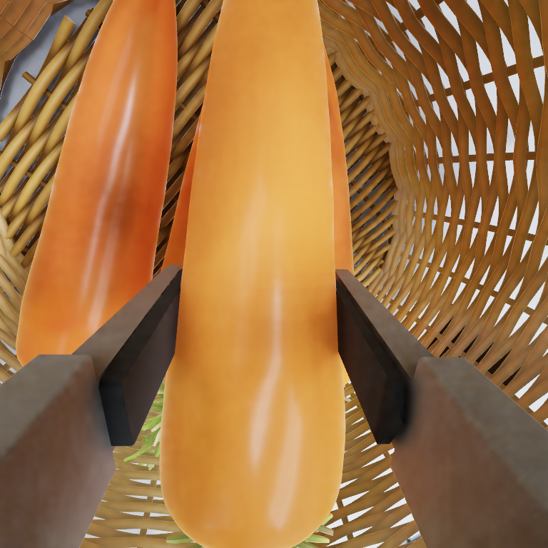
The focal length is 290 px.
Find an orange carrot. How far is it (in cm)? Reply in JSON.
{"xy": [269, 102], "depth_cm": 5.7}
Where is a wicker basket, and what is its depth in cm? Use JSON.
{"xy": [492, 354], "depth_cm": 12.1}
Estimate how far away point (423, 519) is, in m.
0.04
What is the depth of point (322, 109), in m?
0.06
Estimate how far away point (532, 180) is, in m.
0.10
